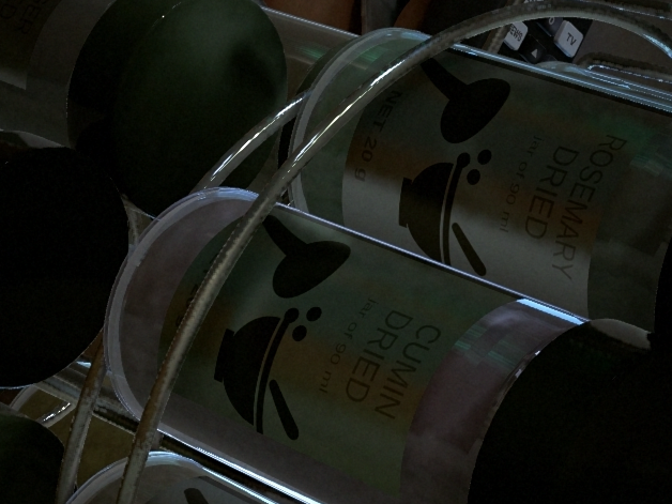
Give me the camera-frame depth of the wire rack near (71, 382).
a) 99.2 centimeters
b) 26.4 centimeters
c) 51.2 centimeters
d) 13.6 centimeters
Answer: c
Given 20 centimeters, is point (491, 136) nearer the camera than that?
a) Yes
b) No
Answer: b
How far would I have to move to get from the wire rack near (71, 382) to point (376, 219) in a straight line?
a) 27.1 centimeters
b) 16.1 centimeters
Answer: b
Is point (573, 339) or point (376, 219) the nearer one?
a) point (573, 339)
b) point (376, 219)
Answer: a
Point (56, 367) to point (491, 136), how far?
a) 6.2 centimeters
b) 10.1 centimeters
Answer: b
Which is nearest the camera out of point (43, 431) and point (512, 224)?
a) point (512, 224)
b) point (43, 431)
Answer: a
